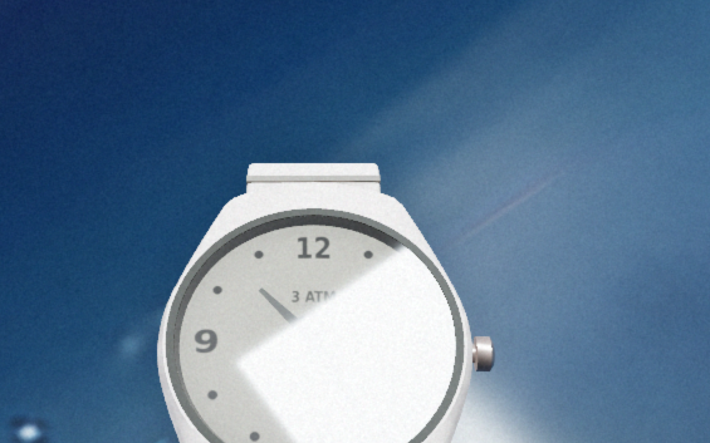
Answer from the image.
spatial distance the white wristwatch at pixel column 284, row 424 to point column 356, row 165 ... 3.7 cm
the white wristwatch at pixel column 284, row 424 depth value ... 11.8 cm
depth at point column 167, row 398 ... 12.1 cm
depth reading for point column 356, row 165 ... 14.1 cm
point column 206, row 251 z distance from camera ... 12.8 cm
point column 440, row 423 depth ... 11.9 cm
point column 451, row 289 → point column 440, row 423 length ... 1.5 cm
camera range to point column 465, row 383 ... 12.2 cm
